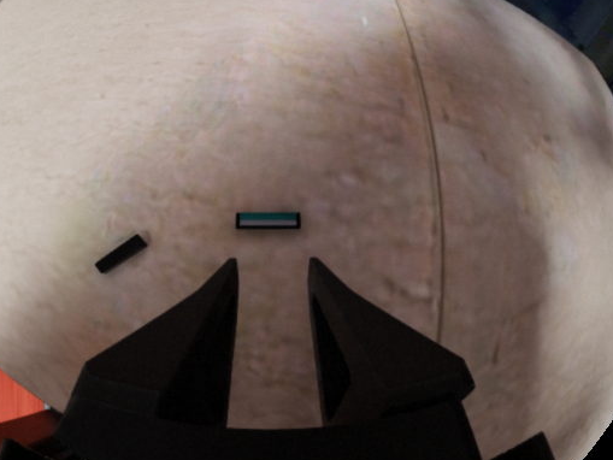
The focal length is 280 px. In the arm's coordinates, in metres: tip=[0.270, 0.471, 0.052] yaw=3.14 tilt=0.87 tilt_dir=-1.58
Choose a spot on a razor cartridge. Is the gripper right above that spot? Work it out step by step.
Razor cartridge: pixel (269, 219)
Going straight down, the gripper lands at: (272, 281)
Gap right in the image: about -0.002 m
Gap up in the image: about 0.038 m
Image right, in the arm's axes = (cos(yaw), sin(yaw)) = (cos(3.14), sin(3.14)) = (-1.000, 0.002)
Image up, in the arm's axes = (-sin(yaw), cos(yaw)) = (-0.002, -1.000)
Move = gap right * image right + gap up * image up = -0.002 * (-1.000, 0.002) + 0.038 * (-0.002, -1.000) = (0.002, -0.038) m
Goal = tip + move = (0.270, 0.471) + (0.002, -0.038) = (0.272, 0.433) m
Distance to move = sqrt(0.002^2 + (-0.038)^2) = 0.038 m
Lined up (within 0.02 m)? 0.038 >= 0.02, so no
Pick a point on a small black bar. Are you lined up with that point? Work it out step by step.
Small black bar: pixel (108, 263)
Going straight down, the gripper lands at: (272, 281)
Gap right in the image: about -0.107 m
Gap up in the image: about 0.007 m
Image right, in the arm's axes = (cos(yaw), sin(yaw)) = (cos(3.14), sin(3.14)) = (-1.000, 0.002)
Image up, in the arm's axes = (-sin(yaw), cos(yaw)) = (-0.002, -1.000)
Move = gap right * image right + gap up * image up = -0.107 * (-1.000, 0.002) + 0.007 * (-0.002, -1.000) = (0.107, -0.007) m
Goal = tip + move = (0.270, 0.471) + (0.107, -0.007) = (0.377, 0.464) m
Distance to move = sqrt(0.107^2 + (-0.007)^2) = 0.107 m
Lined up (within 0.02 m)? 0.107 >= 0.02, so no
